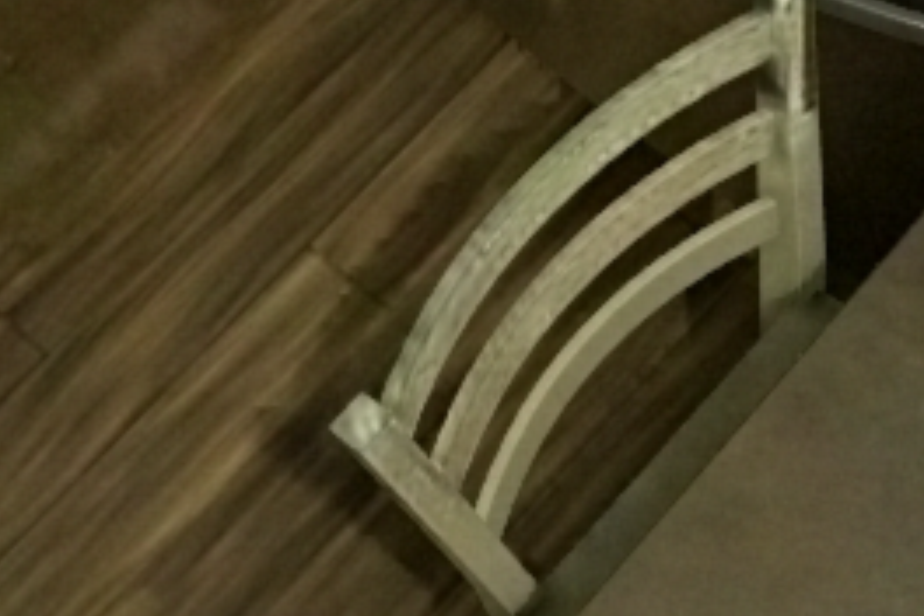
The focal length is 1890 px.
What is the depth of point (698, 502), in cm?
119.0
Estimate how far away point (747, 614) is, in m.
1.158
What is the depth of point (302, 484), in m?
2.256
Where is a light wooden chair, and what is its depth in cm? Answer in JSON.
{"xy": [453, 523], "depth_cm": 132.7}
